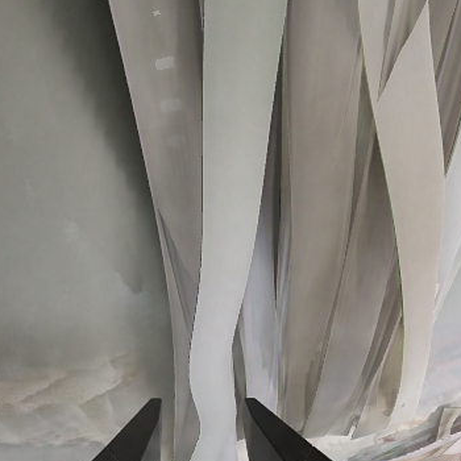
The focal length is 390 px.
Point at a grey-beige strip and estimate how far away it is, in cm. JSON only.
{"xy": [320, 71], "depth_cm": 9.2}
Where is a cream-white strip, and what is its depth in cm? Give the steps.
Location: (402, 138)
Edge pixels: (383, 167), (443, 162)
Apparent size = sqrt((443 - 383)**2 + (167 - 162)**2) = 60 px
Physical size ~ 1.7 cm
Distance from the camera = focal length * physical size / apparent size = 390 * 1.7 / 60 = 11.1 cm
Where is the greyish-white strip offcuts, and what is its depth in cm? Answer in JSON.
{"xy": [445, 418], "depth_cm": 28.6}
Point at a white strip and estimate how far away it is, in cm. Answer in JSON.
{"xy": [250, 7], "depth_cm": 7.7}
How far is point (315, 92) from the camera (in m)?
0.095
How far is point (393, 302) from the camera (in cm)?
15.4
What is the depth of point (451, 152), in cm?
11.4
